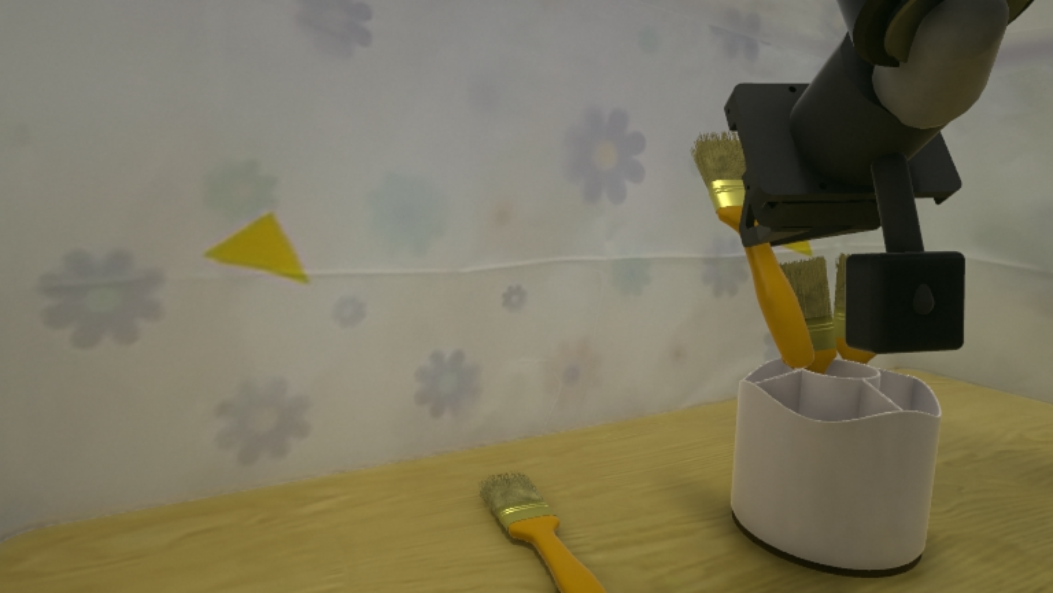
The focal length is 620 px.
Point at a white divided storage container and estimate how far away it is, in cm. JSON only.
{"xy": [857, 516], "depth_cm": 37.5}
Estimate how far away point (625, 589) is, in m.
0.368
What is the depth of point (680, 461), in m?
0.545
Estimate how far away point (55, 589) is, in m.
0.361
